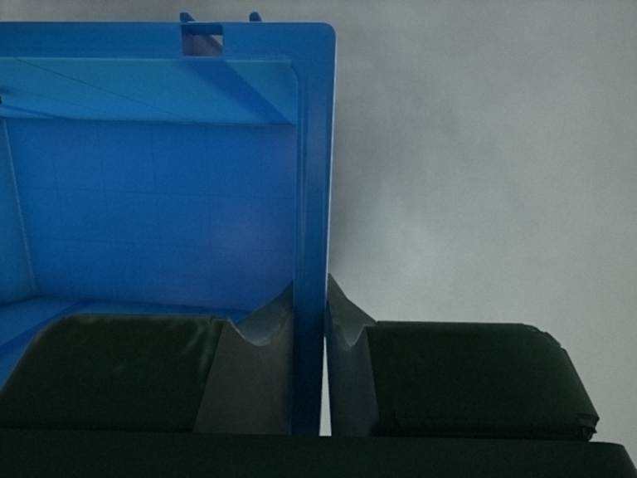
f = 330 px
Of the spot at pixel column 267, row 350 and the spot at pixel column 580, row 161, which is a longer way from the camera? Tell me briefly.
The spot at pixel column 580, row 161 sits farther back.
Please determine how far apart the spot at pixel column 505, row 217 and the spot at pixel column 310, row 425 are. I need it in centimeters. Tell me briefly.
18.8 cm or so.
is the spot at pixel column 310, row 425 behind the spot at pixel column 612, row 319 depth-wise
No.
Is the spot at pixel column 84, row 208 more distant from the camera than 40 cm?
No.
